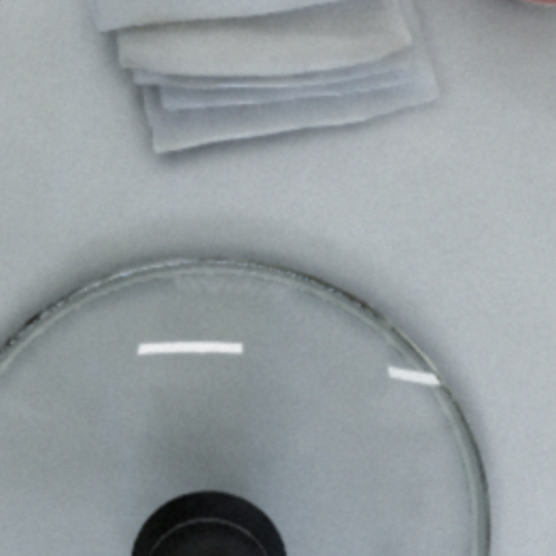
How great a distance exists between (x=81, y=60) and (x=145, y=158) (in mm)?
64

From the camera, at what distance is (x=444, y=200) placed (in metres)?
0.29

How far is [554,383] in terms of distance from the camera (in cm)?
27.6

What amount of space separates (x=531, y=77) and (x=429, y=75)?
0.206 feet

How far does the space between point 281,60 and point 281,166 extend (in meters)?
0.05

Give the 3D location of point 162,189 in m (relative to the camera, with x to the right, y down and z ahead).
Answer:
(-0.052, -0.040, 0.275)

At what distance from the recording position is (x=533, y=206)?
0.959 feet

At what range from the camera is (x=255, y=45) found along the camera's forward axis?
0.875ft

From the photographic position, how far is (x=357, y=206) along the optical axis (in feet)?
0.93

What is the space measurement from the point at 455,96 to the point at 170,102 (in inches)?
5.57

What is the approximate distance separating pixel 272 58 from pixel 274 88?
0.01 meters

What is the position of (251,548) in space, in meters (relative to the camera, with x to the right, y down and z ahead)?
(-0.008, 0.091, 0.197)

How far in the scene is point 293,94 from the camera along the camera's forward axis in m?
0.28

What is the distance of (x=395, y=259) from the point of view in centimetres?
27.9

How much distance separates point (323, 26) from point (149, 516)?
227 mm

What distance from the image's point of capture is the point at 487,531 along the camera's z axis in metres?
0.25

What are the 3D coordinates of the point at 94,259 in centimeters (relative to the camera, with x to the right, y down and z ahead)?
(-8.1, -0.9, 26.6)

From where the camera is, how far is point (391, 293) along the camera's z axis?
27.6 cm
